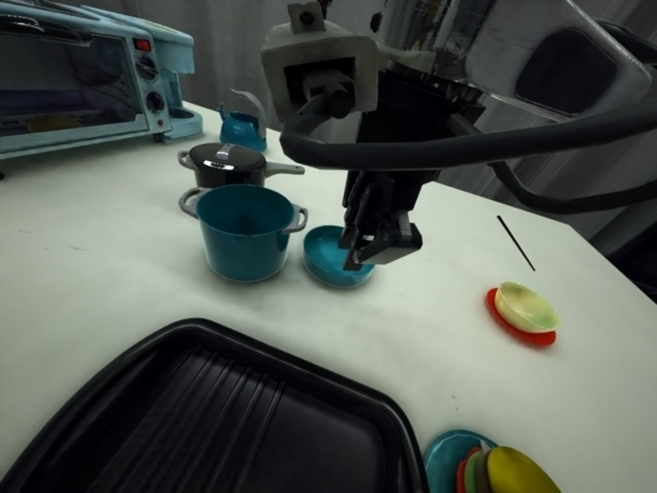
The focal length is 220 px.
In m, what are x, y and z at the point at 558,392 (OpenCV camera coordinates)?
(0.276, 0.175, 0.269)

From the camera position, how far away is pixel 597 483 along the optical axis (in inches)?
8.18

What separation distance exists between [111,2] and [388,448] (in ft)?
5.100

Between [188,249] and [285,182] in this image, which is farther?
[285,182]

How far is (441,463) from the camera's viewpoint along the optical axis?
192 millimetres

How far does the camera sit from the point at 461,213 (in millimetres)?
610

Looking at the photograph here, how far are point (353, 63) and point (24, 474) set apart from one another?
263mm

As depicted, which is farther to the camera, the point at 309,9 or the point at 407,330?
the point at 407,330

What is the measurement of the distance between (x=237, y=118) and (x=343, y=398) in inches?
27.41

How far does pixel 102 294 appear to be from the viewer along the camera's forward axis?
23.9 cm

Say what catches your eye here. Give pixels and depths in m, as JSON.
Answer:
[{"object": "teal kettle", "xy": [230, 132], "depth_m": 0.563}, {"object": "cream bowl", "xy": [531, 318], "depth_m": 0.342}, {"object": "teal pot", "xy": [255, 236], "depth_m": 0.238}, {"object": "black pot lid", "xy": [210, 158], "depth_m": 0.331}]

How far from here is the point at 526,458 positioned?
0.552ft

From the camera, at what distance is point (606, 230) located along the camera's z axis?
104.3 centimetres

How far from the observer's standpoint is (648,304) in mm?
465

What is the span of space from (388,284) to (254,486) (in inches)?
10.22

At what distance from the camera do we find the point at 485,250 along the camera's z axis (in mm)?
486

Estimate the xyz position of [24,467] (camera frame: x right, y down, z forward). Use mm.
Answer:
(-171, 125, 126)

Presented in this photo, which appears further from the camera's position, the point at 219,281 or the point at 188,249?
the point at 188,249
